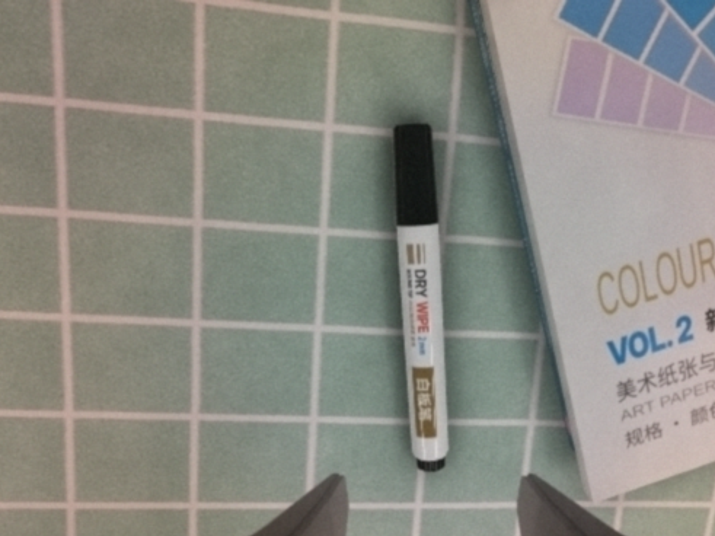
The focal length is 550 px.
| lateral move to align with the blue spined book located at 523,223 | Right: 3.7 cm |
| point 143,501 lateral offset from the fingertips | Left: 11.6 cm |
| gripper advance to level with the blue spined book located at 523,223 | 12.3 cm |
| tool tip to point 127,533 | 17.6 cm |
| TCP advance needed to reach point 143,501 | 6.2 cm |
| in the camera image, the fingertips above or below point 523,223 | Below |
